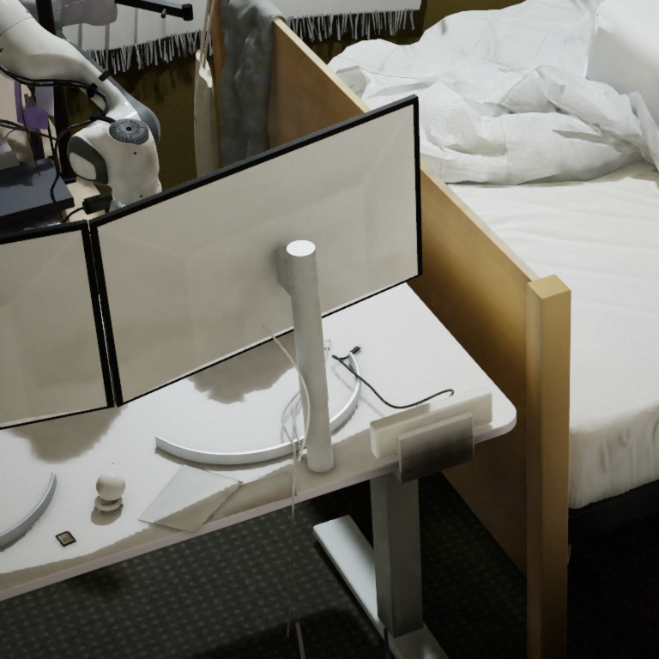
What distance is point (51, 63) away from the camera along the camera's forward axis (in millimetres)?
3447

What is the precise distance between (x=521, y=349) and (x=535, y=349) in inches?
4.90

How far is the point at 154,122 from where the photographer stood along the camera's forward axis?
136.99 inches

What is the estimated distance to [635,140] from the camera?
4252 mm

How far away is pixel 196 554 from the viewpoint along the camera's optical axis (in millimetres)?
4323

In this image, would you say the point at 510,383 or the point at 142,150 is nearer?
the point at 142,150

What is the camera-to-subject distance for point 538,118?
4273mm

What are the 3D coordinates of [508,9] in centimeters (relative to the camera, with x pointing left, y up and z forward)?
(-45.3, 80.9, 490.2)

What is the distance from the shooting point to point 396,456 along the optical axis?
3.304 meters

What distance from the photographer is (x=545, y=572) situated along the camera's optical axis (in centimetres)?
369.0

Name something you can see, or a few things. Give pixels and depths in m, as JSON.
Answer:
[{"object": "flat white sheet", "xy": [176, 502], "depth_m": 3.241}, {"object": "monitor", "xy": [166, 262], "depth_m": 3.029}]

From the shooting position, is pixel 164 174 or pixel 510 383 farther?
pixel 164 174

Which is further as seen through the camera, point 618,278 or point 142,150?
point 618,278

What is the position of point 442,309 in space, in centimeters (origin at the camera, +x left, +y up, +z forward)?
(-22.3, 4.0, 382.7)

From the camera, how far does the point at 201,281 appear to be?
10.100 feet

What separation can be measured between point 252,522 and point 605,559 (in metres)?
0.797

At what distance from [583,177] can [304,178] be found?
1.309 m

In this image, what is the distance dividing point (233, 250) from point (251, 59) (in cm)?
138.3
